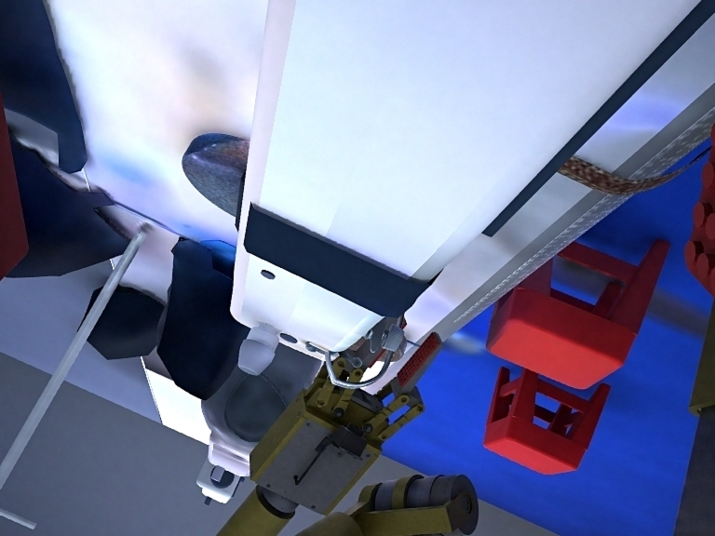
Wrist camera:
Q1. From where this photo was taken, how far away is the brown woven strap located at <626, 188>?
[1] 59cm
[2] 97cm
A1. [1]

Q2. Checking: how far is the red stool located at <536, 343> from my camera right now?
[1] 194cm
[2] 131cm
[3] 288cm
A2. [1]

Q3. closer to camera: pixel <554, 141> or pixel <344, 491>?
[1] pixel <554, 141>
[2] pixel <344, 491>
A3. [1]

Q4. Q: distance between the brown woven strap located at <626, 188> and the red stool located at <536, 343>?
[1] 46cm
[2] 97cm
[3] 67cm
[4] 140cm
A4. [4]

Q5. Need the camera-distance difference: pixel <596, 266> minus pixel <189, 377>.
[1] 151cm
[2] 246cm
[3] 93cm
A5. [3]

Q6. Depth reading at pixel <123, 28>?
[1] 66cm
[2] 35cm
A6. [1]

